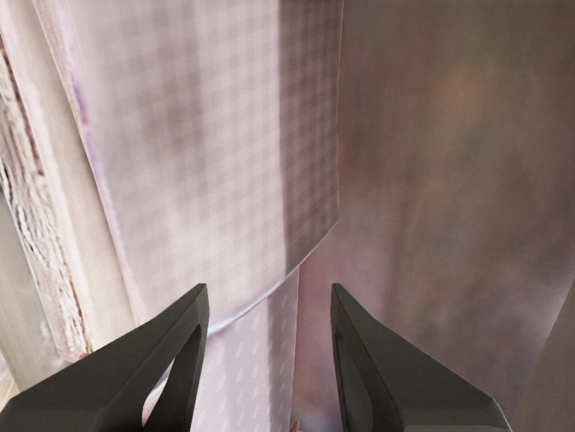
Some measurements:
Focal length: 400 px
[request] Lateral shift needed to align the end effector with the spot at pixel column 31, row 36 (metres)?
[reply] left by 0.106 m
[request] Wrist camera view: which way, up or down, to aim the gripper at the spot at pixel column 276, row 41?
[reply] up
[request] From the fingertips, how far forward (along the gripper axis) is the spot at pixel column 276, row 41 (metres)?
[reply] around 0.207 m
[request] Please report the left/right offset of the spot at pixel column 222, row 207 from the gripper. I need it in metres.
[reply] left by 0.040 m
[request] As seen by the hand camera, should the hand move up or down to line up on the spot at pixel column 31, row 36?
[reply] up
